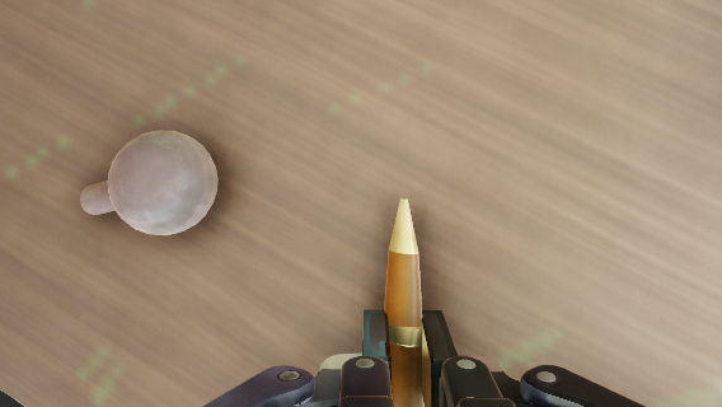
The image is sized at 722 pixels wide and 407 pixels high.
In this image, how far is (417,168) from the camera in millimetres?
212

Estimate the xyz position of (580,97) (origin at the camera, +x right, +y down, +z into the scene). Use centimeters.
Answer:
(7.1, -3.4, 20.2)

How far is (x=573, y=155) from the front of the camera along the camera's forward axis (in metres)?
0.202

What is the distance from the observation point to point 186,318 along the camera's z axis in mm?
228

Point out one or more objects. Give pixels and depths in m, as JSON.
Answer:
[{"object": "sphere-shaped toy", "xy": [141, 173], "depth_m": 0.194}]

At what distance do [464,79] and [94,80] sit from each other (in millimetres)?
139

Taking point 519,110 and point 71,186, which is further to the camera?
point 71,186

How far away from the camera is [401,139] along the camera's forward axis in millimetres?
213

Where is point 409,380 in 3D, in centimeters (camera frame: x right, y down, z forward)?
(1.5, 5.3, 18.7)

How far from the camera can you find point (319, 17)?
21.9 centimetres

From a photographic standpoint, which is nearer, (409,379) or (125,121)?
(409,379)

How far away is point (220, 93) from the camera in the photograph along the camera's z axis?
22.6 cm

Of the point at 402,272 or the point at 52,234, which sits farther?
the point at 52,234

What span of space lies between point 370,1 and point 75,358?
172 mm

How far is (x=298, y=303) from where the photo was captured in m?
0.220

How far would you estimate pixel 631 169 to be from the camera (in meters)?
0.199

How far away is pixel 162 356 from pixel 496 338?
0.121 metres

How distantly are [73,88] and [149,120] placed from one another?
0.115 ft
